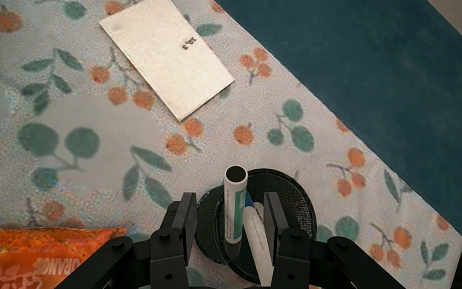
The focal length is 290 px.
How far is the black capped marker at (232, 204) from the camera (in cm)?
21.8
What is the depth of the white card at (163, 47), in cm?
33.8
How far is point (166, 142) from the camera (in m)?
0.32
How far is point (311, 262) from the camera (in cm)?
12.2
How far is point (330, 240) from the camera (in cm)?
12.4
